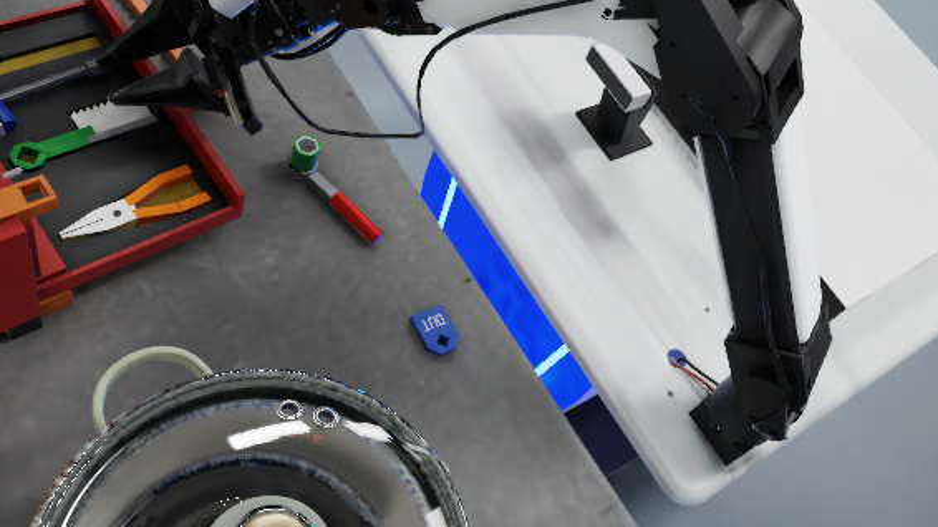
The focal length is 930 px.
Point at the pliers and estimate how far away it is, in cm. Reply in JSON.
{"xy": [120, 212], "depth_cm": 69.7}
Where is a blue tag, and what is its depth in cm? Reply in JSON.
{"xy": [428, 322], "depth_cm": 77.1}
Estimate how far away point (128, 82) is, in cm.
76.5
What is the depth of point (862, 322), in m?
0.936
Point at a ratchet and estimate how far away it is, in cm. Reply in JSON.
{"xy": [360, 216], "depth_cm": 79.5}
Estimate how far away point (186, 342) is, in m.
0.700
